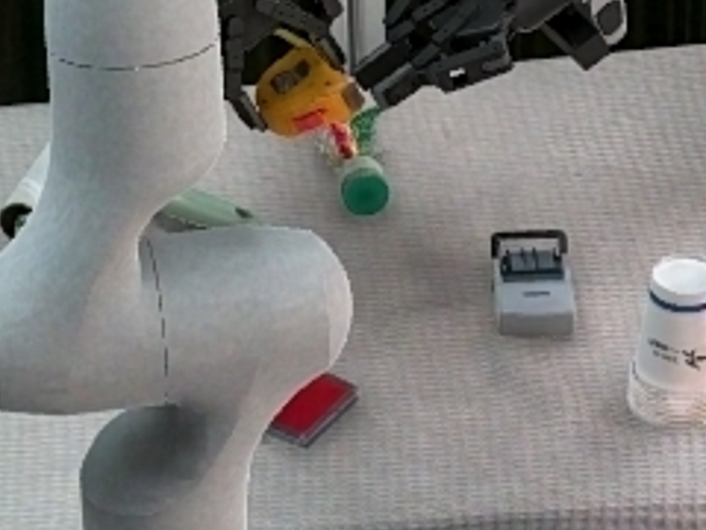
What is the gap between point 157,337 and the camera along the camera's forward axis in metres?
2.844

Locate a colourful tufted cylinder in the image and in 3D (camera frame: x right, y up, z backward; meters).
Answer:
(375, 189), at (0.018, 0.060, -3.565)

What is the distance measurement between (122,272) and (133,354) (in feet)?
0.181

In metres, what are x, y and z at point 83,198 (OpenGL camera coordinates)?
(-0.170, 0.042, -2.814)

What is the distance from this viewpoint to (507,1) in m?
3.402

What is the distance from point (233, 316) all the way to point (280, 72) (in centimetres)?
61.9

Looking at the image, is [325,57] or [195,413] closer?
[195,413]

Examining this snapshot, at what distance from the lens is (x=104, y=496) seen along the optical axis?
2.935 meters

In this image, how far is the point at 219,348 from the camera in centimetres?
285.3

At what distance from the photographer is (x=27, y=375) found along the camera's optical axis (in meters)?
2.843

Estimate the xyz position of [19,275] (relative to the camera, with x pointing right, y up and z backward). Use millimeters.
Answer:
(-213, -7, -2841)

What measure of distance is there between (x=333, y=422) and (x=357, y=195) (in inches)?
10.88

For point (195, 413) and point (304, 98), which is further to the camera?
point (304, 98)

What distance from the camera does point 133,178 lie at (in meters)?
2.800

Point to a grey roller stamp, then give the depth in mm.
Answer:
(539, 292), 3443 mm

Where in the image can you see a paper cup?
(683, 295)

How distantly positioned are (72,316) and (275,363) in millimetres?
138

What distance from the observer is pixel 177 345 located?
2847mm

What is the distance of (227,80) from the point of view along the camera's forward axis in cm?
341.0

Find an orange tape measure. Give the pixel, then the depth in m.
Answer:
(307, 104), 3.412 m
